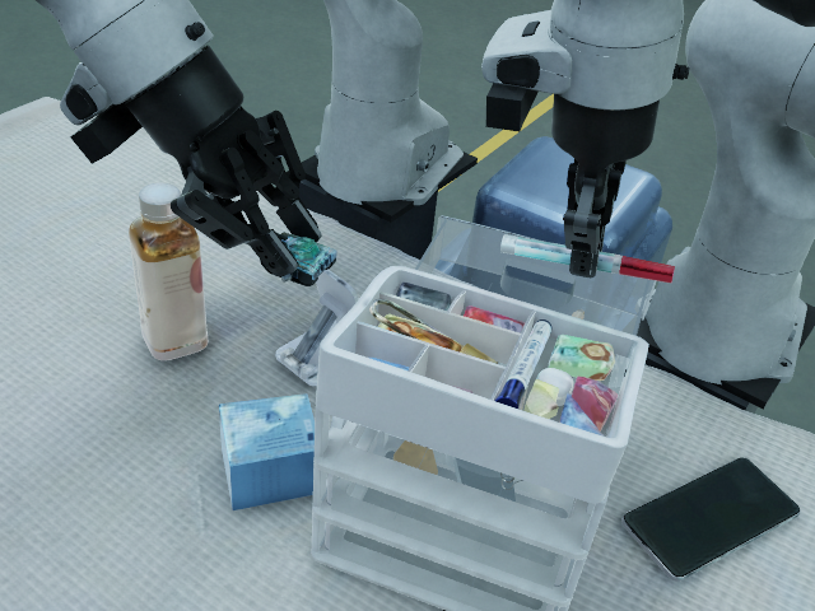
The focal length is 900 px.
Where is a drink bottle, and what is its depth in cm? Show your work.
Position in the image: (162, 326)
Endpoints: (136, 288), (202, 280)
Apparent size = √((202 - 136)² + (288 - 280)²) = 66 px
Actual size ≈ 6.7 cm
Depth = focal length × actual size / apparent size = 900 × 6.7 / 66 = 91.4 cm
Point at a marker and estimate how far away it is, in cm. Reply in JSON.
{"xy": [544, 247], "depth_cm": 76.1}
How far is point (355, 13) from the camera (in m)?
1.04
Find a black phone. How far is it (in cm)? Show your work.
Position in the image: (694, 537)
Endpoints: (691, 481), (731, 553)
Apparent size = √((731 - 691)² + (553 - 481)²) = 82 px
Actual size ≈ 7.9 cm
Depth = focal length × actual size / apparent size = 900 × 7.9 / 82 = 86.7 cm
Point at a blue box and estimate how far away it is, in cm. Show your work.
Position in the image: (271, 427)
Endpoints: (263, 398), (275, 502)
Apparent size = √((275 - 263)² + (502 - 398)²) = 105 px
Actual size ≈ 9.4 cm
Depth = focal length × actual size / apparent size = 900 × 9.4 / 105 = 80.6 cm
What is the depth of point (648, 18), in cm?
57.2
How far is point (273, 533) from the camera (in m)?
0.79
